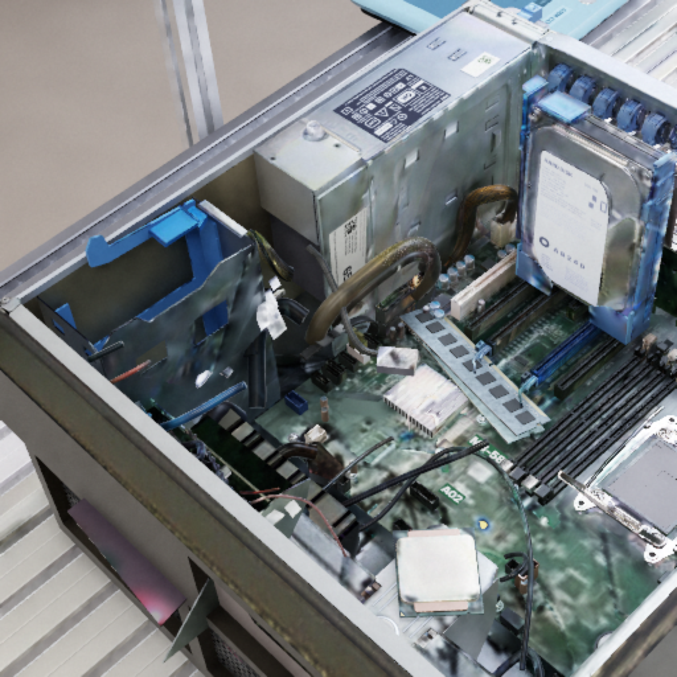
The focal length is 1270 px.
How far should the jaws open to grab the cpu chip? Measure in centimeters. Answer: 4.5
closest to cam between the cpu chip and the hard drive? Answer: cpu chip
